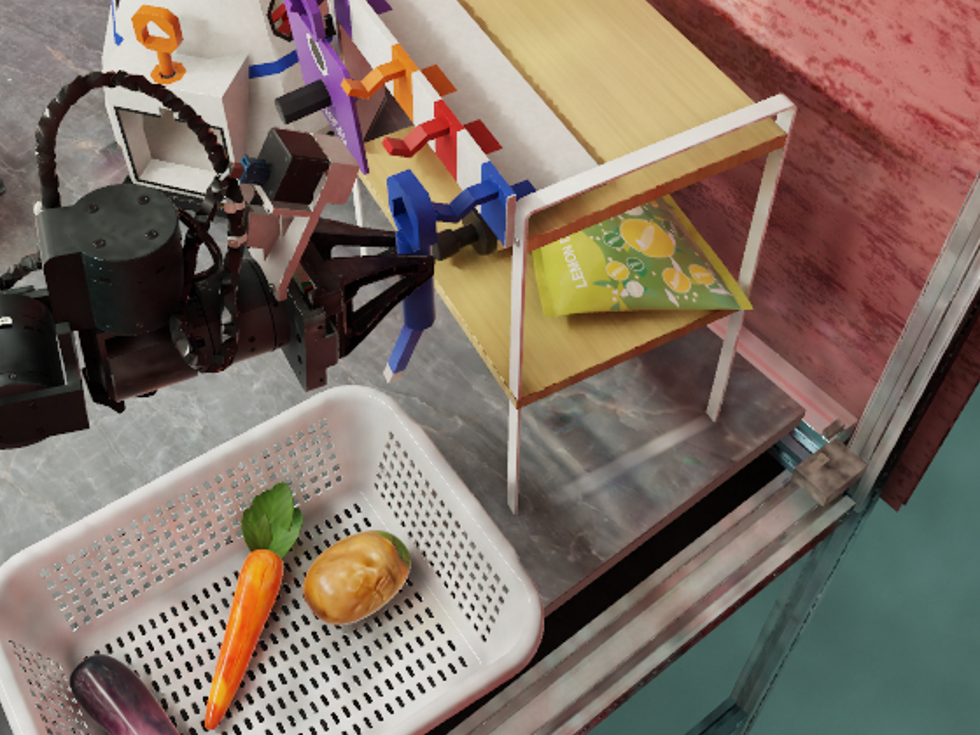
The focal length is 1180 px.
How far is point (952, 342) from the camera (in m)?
0.86
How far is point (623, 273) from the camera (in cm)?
88.5
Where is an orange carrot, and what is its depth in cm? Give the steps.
Position in the image: (268, 529)
Edge pixels: (208, 698), (285, 483)
Size in pixels = √((285 - 208)² + (698 - 483)²) = 228 px
Real size ≈ 17.3 cm
Depth = focal length × real size / size in pixels = 1180 × 17.3 / 228 = 89.5 cm
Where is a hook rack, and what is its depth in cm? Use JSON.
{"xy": [524, 133], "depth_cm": 77.9}
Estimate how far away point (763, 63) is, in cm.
90.4
